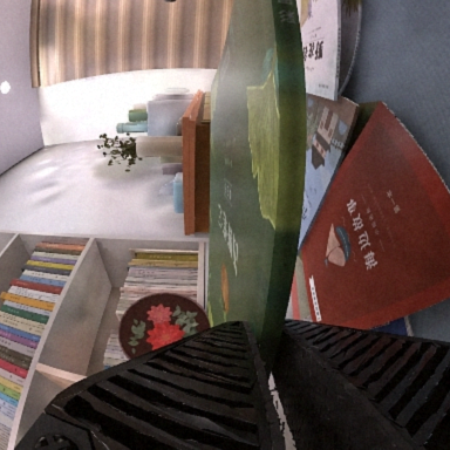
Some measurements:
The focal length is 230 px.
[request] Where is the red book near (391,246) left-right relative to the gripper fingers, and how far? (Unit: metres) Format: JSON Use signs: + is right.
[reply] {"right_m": 0.126}
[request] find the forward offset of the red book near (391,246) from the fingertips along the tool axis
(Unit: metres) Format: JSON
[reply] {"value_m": 0.081}
